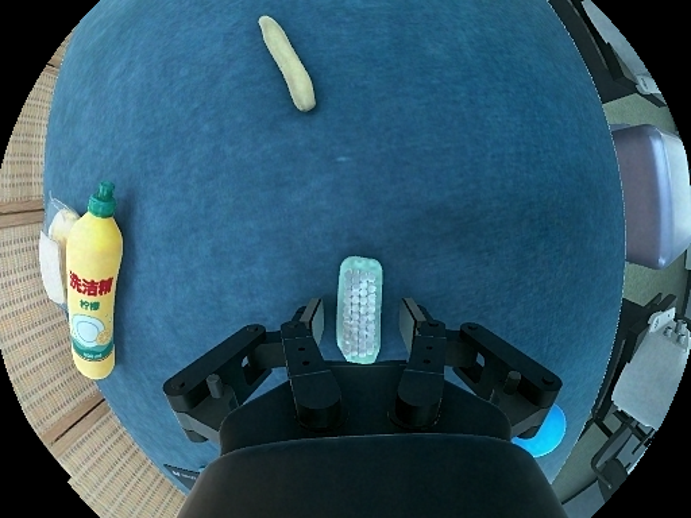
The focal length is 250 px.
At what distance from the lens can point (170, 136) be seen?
0.488 ft

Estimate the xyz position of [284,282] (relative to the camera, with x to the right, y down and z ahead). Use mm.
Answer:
(-43, 16, 166)

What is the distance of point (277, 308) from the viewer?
0.170 meters

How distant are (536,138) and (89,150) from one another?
447 millimetres

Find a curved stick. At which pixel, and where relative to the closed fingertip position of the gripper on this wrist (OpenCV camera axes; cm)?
[270, 37], offset (-6.3, -19.2, -3.4)

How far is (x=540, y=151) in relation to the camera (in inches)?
5.46

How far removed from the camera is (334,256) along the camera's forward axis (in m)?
0.161

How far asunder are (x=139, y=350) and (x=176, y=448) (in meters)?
0.188

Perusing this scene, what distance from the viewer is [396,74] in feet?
0.445

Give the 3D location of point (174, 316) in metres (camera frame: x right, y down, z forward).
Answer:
(-0.151, 0.051, 0.177)

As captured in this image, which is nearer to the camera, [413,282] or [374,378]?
[374,378]

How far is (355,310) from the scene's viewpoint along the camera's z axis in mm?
148

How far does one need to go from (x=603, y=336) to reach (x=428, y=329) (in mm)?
285

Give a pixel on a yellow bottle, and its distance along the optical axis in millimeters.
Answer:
(88, 281), 124 millimeters

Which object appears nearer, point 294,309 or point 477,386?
point 477,386

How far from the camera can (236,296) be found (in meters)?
0.170

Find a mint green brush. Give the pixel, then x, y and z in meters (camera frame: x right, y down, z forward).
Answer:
(355,325), at (0.006, 0.042, 0.150)

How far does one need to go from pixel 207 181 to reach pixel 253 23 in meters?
0.145

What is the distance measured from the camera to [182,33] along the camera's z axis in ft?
0.416

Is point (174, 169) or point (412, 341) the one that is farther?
point (174, 169)
